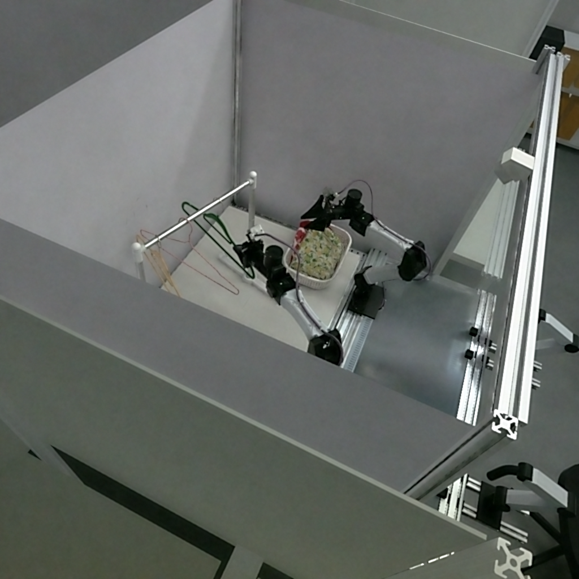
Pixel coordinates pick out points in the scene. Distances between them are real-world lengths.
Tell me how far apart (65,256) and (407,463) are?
702 mm

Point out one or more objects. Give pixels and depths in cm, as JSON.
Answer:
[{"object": "clothes rack", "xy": [251, 203], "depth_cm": 159.0}]

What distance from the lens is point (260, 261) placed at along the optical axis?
1396 mm

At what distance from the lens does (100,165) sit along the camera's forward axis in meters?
1.25

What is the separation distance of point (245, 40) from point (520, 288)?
143.7 centimetres

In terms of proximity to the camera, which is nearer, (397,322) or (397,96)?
(397,96)

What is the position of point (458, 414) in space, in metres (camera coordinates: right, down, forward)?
(0.625, 0.464, 1.654)

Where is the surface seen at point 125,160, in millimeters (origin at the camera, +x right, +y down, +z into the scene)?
(-495, -389, 1351)

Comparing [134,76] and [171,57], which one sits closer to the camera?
[134,76]

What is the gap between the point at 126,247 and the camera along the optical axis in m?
1.54

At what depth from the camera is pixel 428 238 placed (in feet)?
6.50

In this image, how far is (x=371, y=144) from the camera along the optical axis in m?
1.77

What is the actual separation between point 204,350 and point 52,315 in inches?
16.50

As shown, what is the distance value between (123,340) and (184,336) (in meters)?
0.20

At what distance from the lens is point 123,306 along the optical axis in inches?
32.11

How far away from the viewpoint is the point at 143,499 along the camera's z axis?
204.3cm

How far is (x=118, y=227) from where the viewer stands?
145.0 cm

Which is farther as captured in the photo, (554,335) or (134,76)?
(554,335)
